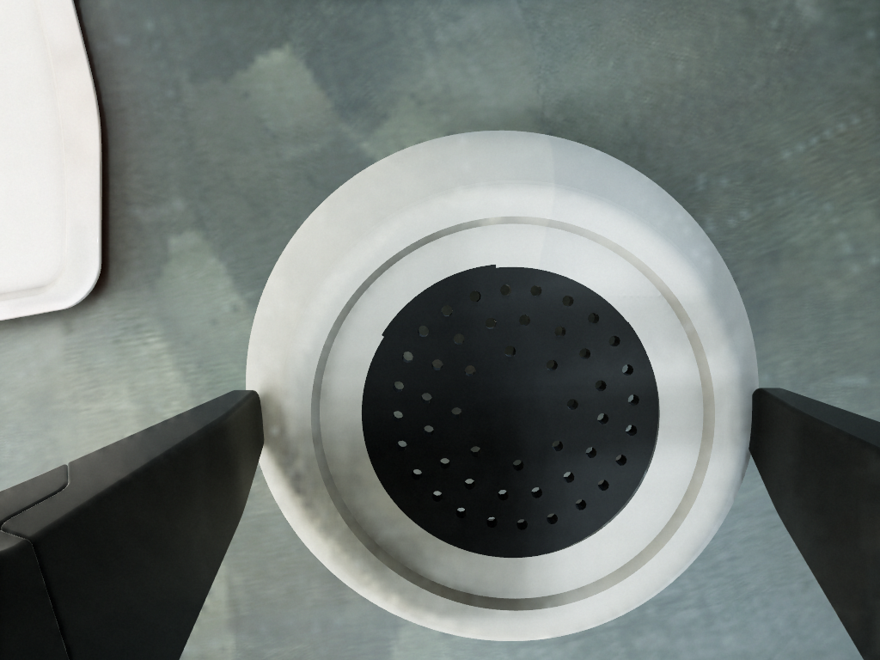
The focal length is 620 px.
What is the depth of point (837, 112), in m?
0.239
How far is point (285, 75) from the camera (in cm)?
24.9
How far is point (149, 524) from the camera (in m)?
0.075
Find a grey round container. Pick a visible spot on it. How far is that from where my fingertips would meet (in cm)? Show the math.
Where the fingertips would meet: pixel (494, 418), depth: about 10.8 cm
Grey round container: pixel (394, 235), depth: about 9.6 cm
Ahead = object depth - fingertip depth = 9.6 - 10.8 = -1.2 cm
Right of the fingertips: about -1.7 cm
Down from the fingertips: about -3.0 cm
Straight-line distance = sqrt(ahead^2 + right^2 + down^2) = sqrt((-1.2)^2 + (-1.7)^2 + (-3.0)^2) = 3.7 cm
